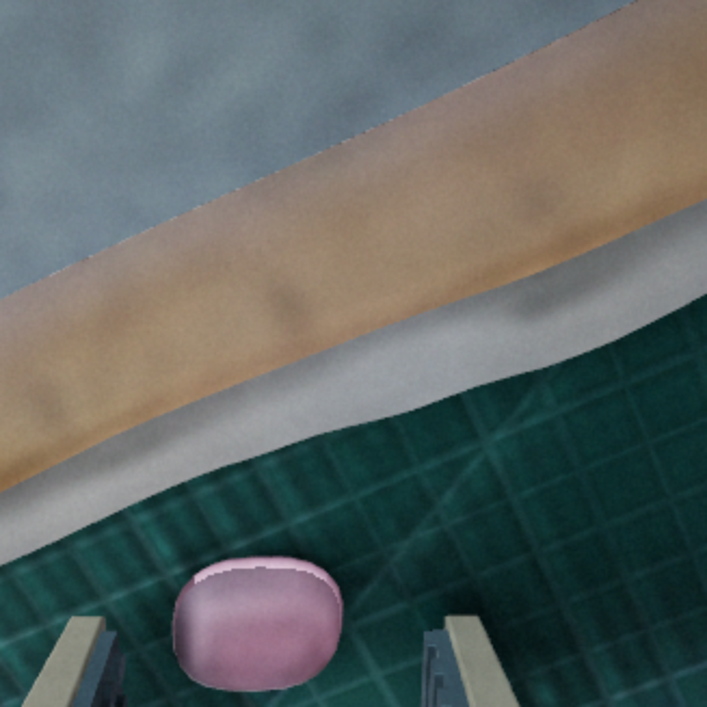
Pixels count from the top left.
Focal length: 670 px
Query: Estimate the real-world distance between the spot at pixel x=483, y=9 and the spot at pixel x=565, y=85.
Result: It comes to 1.3 centimetres.
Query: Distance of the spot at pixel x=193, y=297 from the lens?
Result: 8.4 centimetres, roughly.
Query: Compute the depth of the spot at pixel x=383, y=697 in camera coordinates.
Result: Its depth is about 11.6 centimetres.
